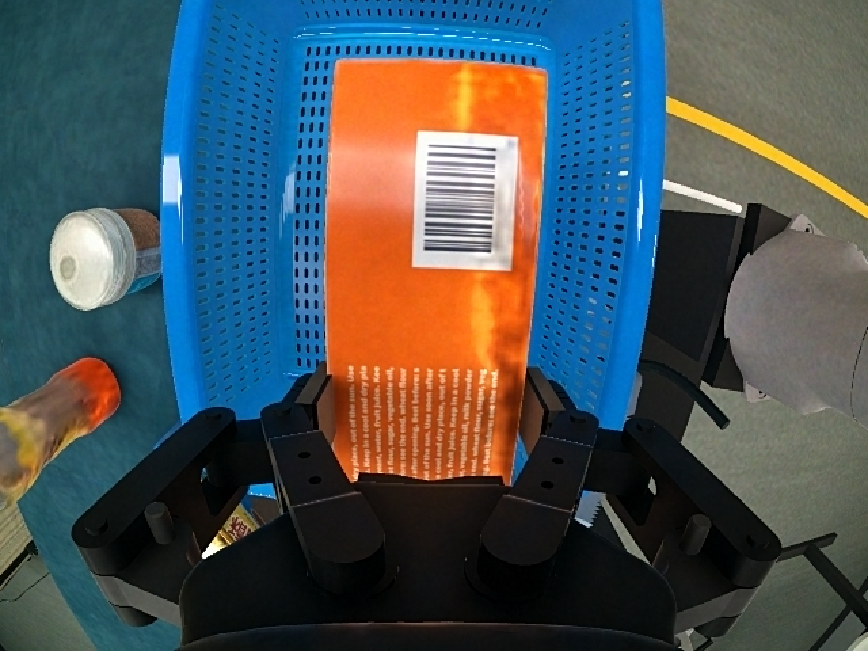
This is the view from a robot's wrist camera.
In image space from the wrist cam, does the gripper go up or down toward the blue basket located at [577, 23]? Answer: up
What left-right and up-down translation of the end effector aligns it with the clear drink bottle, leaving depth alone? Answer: 29.8 centimeters to the left, 8.1 centimeters down
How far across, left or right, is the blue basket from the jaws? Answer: 9.8 centimeters to the right
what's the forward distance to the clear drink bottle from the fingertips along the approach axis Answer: about 7.0 centimeters
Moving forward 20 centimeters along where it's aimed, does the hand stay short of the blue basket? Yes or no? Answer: no
